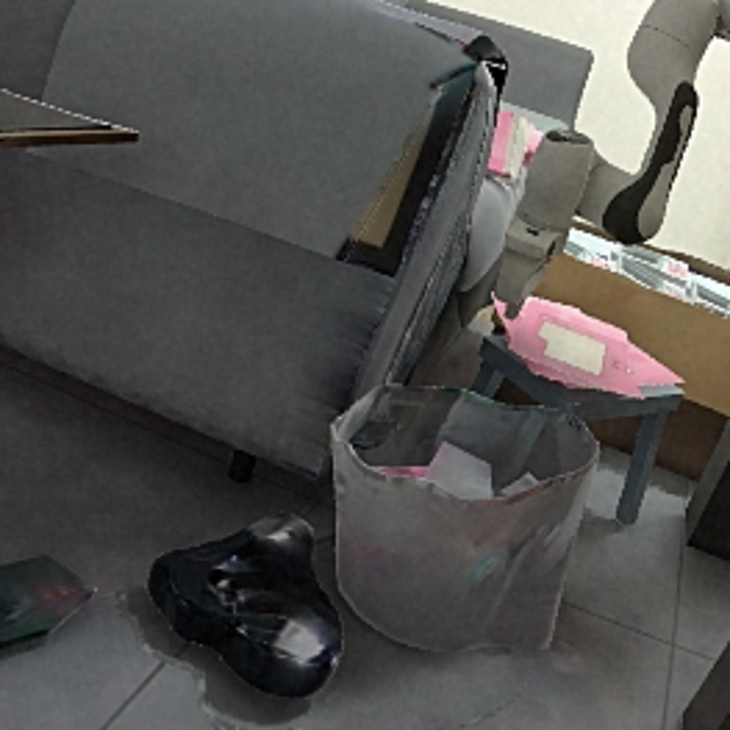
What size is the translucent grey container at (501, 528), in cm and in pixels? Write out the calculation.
Actual size ≈ 34.6 cm
Edges: (420, 649), (474, 394)
Size in the image = √((474 - 420)² + (649 - 394)²) = 261 px
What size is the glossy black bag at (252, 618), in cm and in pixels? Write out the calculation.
Actual size ≈ 17.9 cm
Edges: (187, 641), (326, 593)
Size in the image = √((326 - 187)² + (641 - 593)²) = 147 px
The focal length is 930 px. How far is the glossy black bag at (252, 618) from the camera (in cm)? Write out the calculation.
Distance from the camera = focal length · actual size / size in the image = 930 · 17.9 / 147 = 113.2 cm
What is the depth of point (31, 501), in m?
1.257
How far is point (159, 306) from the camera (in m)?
1.263
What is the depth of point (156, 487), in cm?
135.9
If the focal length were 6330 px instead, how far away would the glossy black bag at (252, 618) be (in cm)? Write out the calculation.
Distance from the camera = focal length · actual size / size in the image = 6330 · 17.9 / 147 = 770.8 cm
